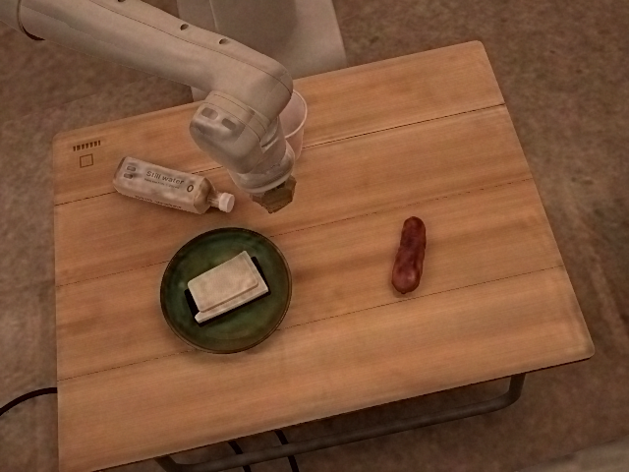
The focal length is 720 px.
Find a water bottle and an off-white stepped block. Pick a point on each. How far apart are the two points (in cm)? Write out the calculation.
Water bottle: at (175, 195), depth ≈ 118.0 cm
Off-white stepped block: at (240, 281), depth ≈ 108.2 cm
Difference across the image ≈ 17.9 cm
Depth difference = 118.0 - 108.2 = 9.8 cm
Straight-line distance = √(difference across the image² + depth difference²) = √(17.9² + 9.8²) = 20.4 cm
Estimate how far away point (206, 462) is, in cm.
146.6
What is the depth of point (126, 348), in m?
1.131
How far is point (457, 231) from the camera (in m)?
1.154
